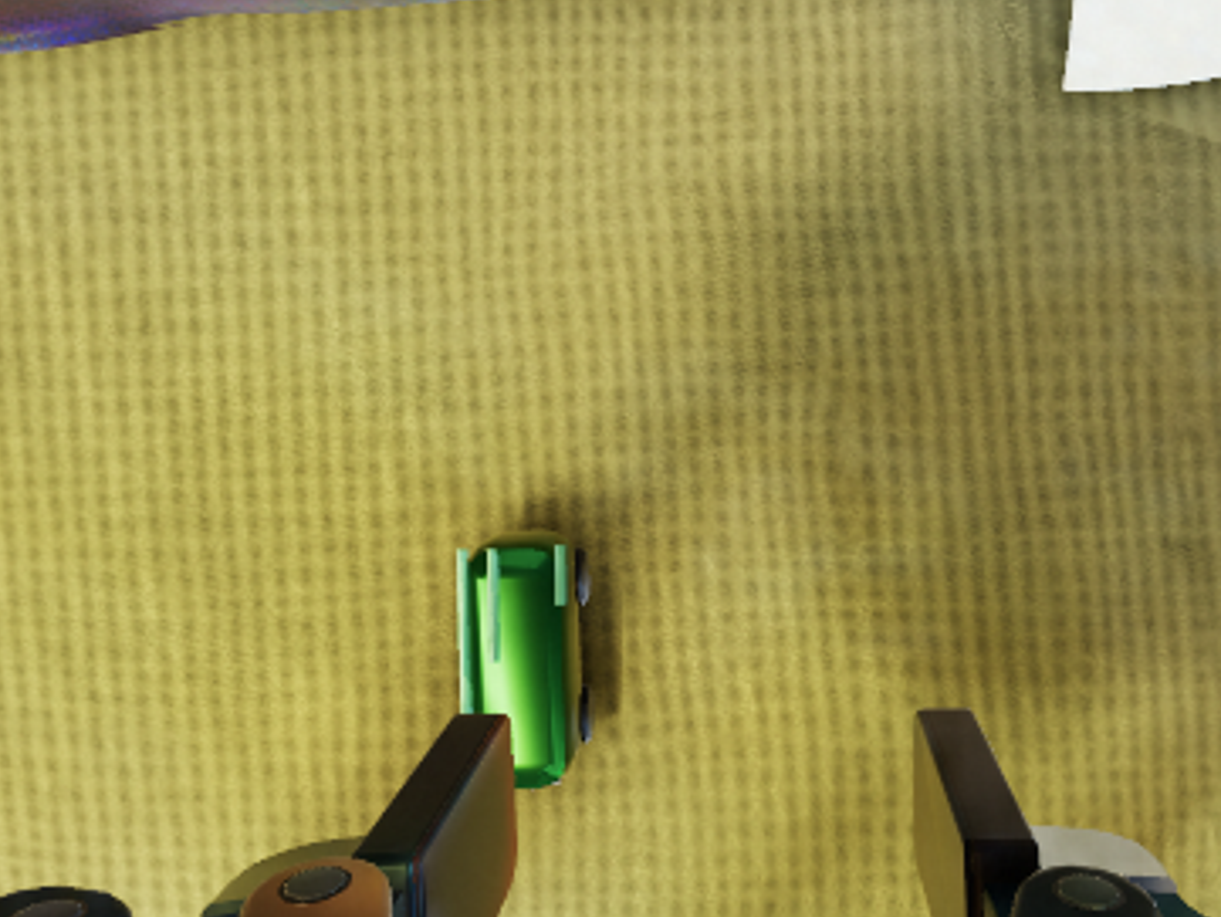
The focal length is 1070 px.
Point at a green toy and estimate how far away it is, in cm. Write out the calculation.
Pixel: (522, 681)
Endpoints: (521, 531), (530, 788)
Size in pixels = √((530 − 521)² + (788 − 531)²) = 257 px
Real size ≈ 5.8 cm
Depth = focal length × real size ÷ size in pixels = 1070 × 5.8 ÷ 257 = 24.1 cm
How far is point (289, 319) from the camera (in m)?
0.268
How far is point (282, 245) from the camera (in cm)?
26.9
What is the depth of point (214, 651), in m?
0.269
